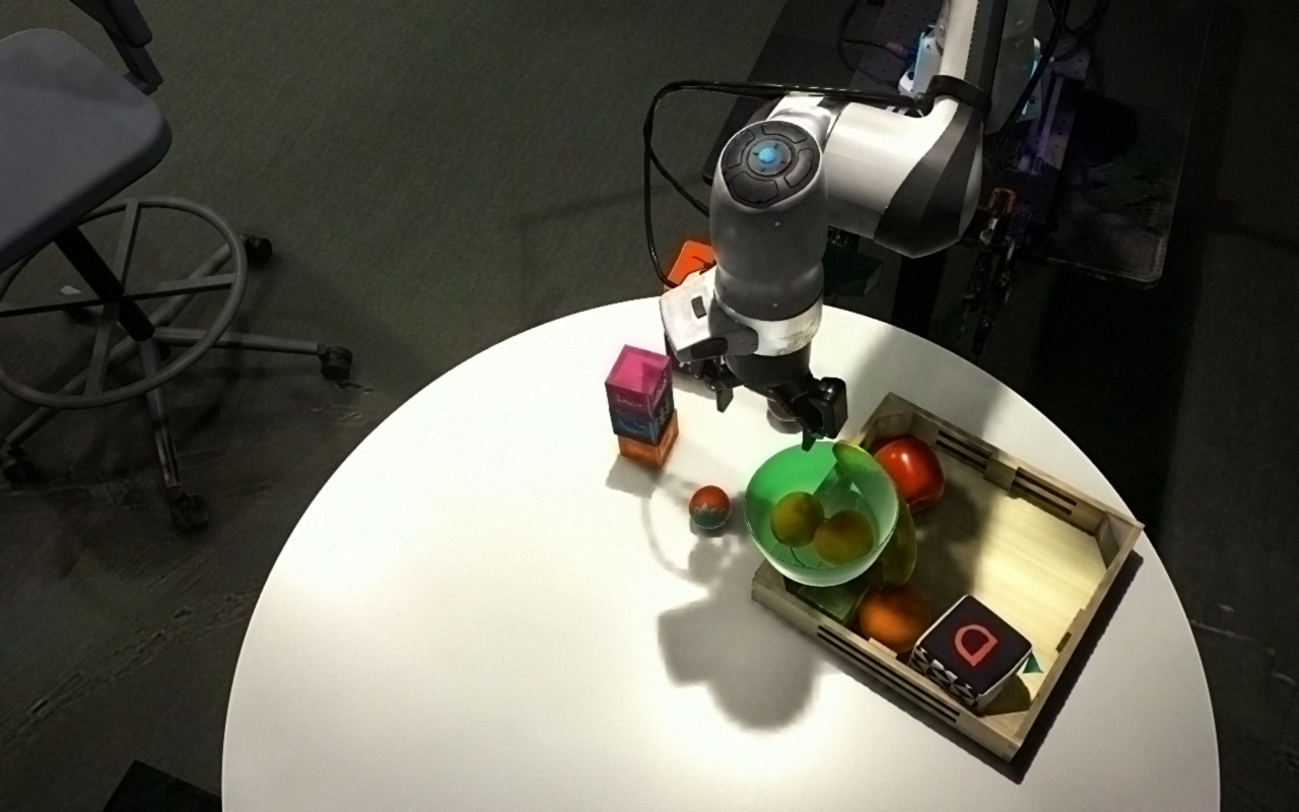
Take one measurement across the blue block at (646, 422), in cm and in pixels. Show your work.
Real size ≈ 7.0 cm
Opposite edges: (616, 434), (673, 413)
Size in the image = √((673 − 616)² + (434 − 413)²) = 61 px
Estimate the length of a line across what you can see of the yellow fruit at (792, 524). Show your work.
Real size ≈ 6.0 cm
Opposite edges: (781, 544), (811, 494)
Size in the image = √((811 − 781)² + (544 − 494)²) = 58 px
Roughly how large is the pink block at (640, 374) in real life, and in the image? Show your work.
Real size ≈ 7.4 cm
Opposite edges: (629, 415), (648, 350)
Size in the image = √((648 − 629)² + (415 − 350)²) = 68 px
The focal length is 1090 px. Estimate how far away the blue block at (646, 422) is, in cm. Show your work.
Depth = focal length × real size / size in the image = 1090 × 7.0 / 61 = 125.1 cm
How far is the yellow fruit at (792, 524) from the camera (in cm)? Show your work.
Depth = focal length × real size / size in the image = 1090 × 6.0 / 58 = 112.8 cm
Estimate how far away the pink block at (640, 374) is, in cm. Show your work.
Depth = focal length × real size / size in the image = 1090 × 7.4 / 68 = 118.6 cm
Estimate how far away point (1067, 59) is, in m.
1.532
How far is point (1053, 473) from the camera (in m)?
1.224
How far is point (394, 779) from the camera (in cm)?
109.2
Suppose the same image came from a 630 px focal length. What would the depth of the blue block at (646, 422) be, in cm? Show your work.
Depth = focal length × real size / size in the image = 630 × 7.0 / 61 = 72.3 cm
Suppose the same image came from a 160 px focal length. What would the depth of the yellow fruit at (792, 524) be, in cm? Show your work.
Depth = focal length × real size / size in the image = 160 × 6.0 / 58 = 16.6 cm
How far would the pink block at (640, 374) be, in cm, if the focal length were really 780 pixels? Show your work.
Depth = focal length × real size / size in the image = 780 × 7.4 / 68 = 84.9 cm
